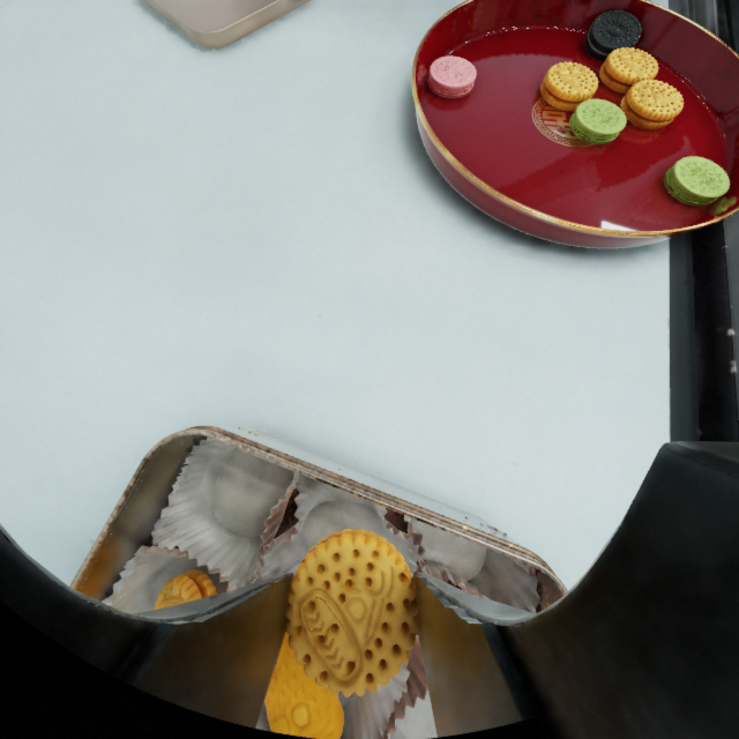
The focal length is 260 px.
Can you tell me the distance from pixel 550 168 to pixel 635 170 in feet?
0.246

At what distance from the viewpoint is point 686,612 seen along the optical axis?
0.059 feet

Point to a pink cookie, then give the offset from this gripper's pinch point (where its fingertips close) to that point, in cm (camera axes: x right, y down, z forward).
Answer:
(448, 82), offset (7.9, -34.1, 14.3)

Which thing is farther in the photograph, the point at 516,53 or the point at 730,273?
the point at 516,53

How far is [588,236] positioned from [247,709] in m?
0.292

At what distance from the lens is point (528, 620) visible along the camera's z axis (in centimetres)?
3.5

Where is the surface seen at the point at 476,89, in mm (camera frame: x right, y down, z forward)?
(103, -271, 256)

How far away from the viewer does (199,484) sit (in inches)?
6.02

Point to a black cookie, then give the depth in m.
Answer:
(616, 32), 0.262 m

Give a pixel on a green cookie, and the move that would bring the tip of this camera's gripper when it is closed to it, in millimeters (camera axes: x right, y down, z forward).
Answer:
(707, 178), offset (283, -233, 115)

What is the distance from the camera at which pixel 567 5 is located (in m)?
0.273

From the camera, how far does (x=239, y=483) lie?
162 mm

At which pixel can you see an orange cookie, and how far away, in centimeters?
(370, 634), 9.1 centimeters

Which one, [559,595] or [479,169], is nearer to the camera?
[559,595]

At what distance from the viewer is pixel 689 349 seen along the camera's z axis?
0.210 meters

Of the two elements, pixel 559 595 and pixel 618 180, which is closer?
pixel 559 595

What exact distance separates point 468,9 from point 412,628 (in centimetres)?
47.7

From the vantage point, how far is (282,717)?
0.117 metres

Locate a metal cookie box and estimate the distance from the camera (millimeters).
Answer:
[151, 484], 122 millimeters

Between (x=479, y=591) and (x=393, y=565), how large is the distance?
87mm

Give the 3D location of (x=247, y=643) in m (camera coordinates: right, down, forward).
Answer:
(-0.030, 0.068, 0.065)

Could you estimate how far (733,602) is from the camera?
16 millimetres
